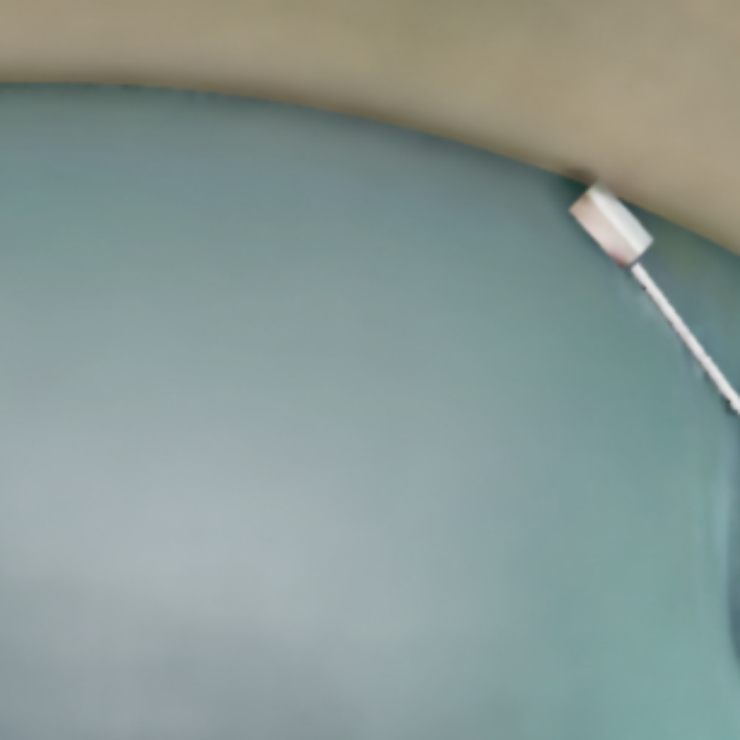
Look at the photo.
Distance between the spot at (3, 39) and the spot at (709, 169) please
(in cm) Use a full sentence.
The distance from the spot at (3, 39) to the spot at (709, 169) is 15cm.
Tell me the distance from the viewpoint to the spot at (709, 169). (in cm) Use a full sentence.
Seen from the camera, the spot at (709, 169) lies at a depth of 14cm.
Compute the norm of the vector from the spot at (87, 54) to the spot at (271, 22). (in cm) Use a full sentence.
The direct distance between the spot at (87, 54) and the spot at (271, 22) works out to 4cm.
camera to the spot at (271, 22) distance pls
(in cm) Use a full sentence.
The spot at (271, 22) has a depth from the camera of 11cm.
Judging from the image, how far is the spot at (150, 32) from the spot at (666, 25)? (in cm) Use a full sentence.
Between the spot at (150, 32) and the spot at (666, 25), the distance is 9cm.
